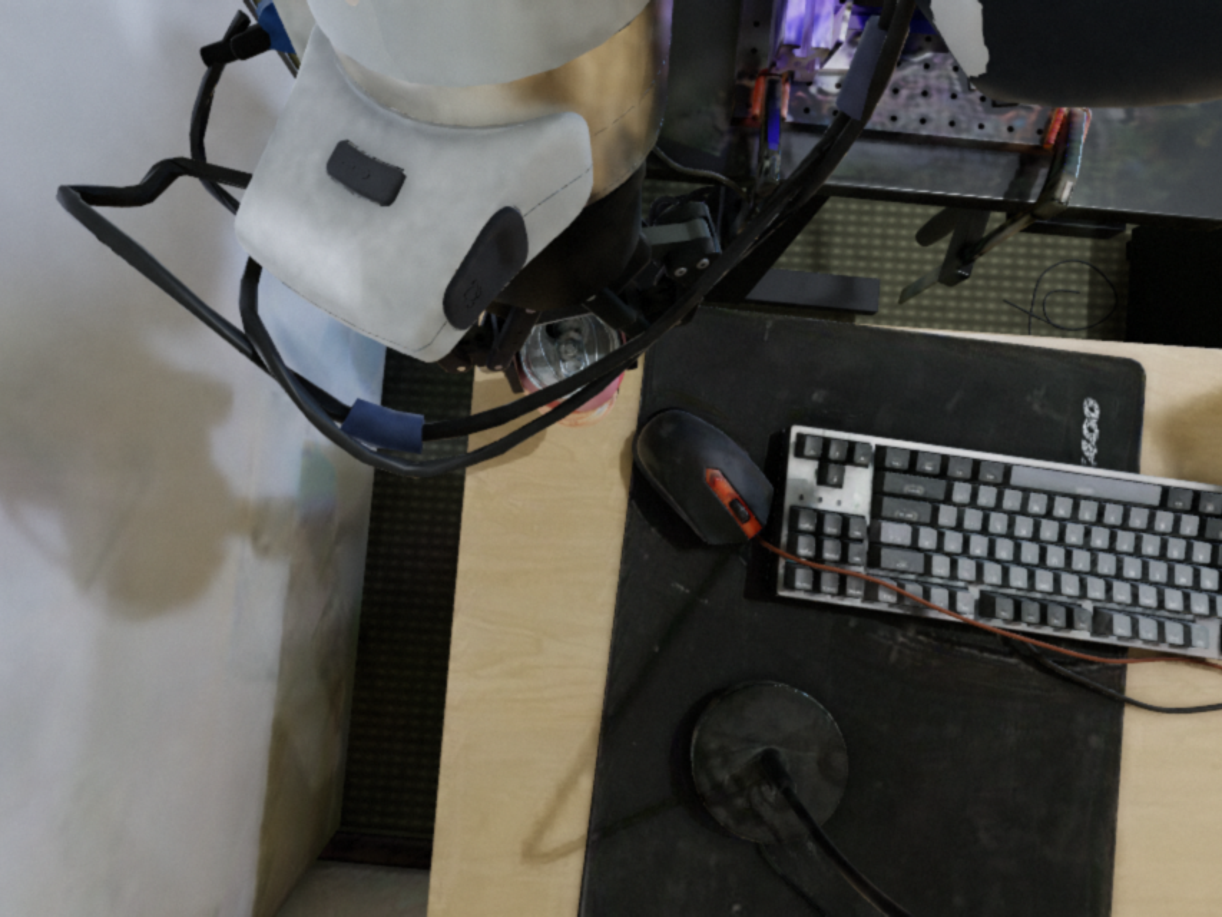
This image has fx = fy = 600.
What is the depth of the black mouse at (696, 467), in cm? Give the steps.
True size ≈ 12.2 cm
Edges: (648, 416), (759, 533)
Size in the image = √((759 - 648)² + (533 - 416)²) = 161 px
Depth = focal length × true size / size in the image = 600 × 12.2 / 161 = 45.5 cm
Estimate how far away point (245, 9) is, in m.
0.695
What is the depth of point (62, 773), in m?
0.519
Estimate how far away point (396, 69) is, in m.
0.128
